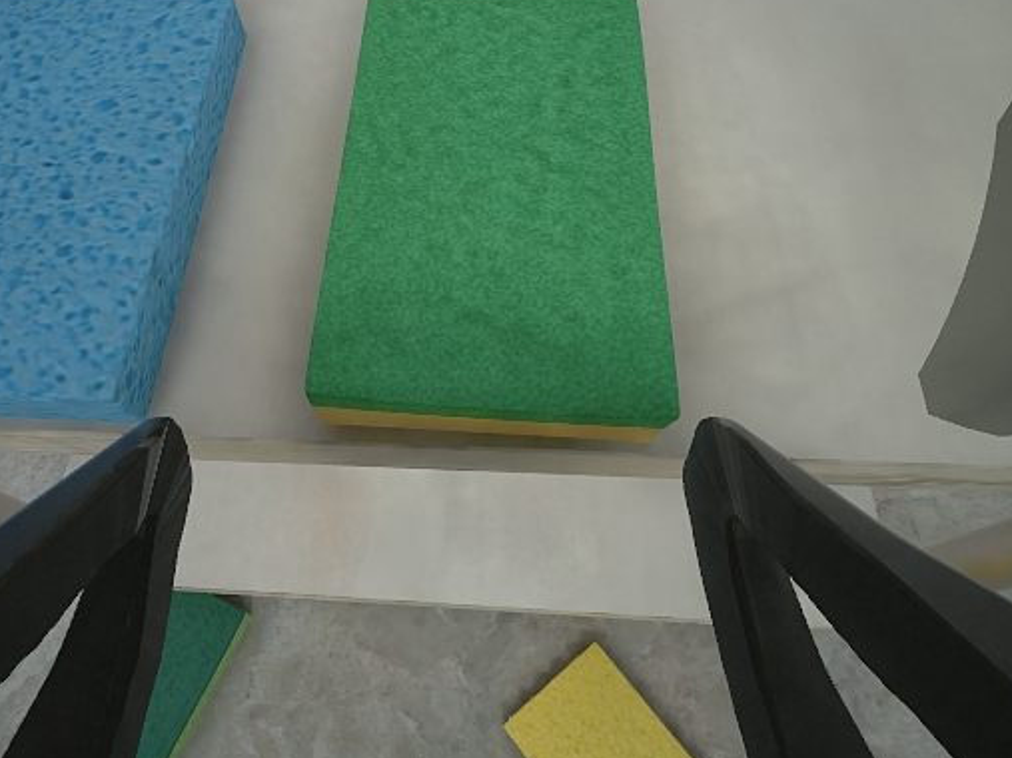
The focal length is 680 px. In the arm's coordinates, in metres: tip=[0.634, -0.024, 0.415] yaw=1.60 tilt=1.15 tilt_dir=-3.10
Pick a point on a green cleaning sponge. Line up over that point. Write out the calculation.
Green cleaning sponge: at (488, 308)
Spot straight below the gripper: (453, 642)
Offset right in the picture ≈ 0.011 m
Offset up in the picture ≈ 0.033 m
Picture right, in the arm's axes = (cos(yaw), sin(yaw)) = (cos(1.60), sin(1.60)) = (-0.029, 1.000)
Picture up, in the arm's axes = (-sin(yaw), cos(yaw)) = (-1.000, -0.029)
Move = offset right * picture right + offset up * picture up = 0.011 * (-0.029, 1.000) + 0.033 * (-1.000, -0.029) = (-0.033, 0.010) m
Target = tip + move = (0.634, -0.024) + (-0.033, 0.010) = (0.601, -0.014) m
Distance to move = sqrt((-0.033)^2 + 0.010^2) = 0.034 m
Already lined up (within 0.02 m)? 0.034 >= 0.02, so no
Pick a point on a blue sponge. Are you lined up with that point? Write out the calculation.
Blue sponge: at (78, 218)
Spot straight below the gripper: (453, 642)
Offset right in the picture ≈ -0.077 m
Offset up in the picture ≈ 0.060 m
Picture right, in the arm's axes = (cos(yaw), sin(yaw)) = (cos(1.60), sin(1.60)) = (-0.029, 1.000)
Picture up, in the arm's axes = (-sin(yaw), cos(yaw)) = (-1.000, -0.029)
Move = offset right * picture right + offset up * picture up = -0.077 * (-0.029, 1.000) + 0.060 * (-1.000, -0.029) = (-0.058, -0.079) m
Target = tip + move = (0.634, -0.024) + (-0.058, -0.079) = (0.576, -0.103) m
Distance to move = sqrt((-0.058)^2 + (-0.079)^2) = 0.098 m
Lined up (within 0.02 m)? 0.098 >= 0.02, so no
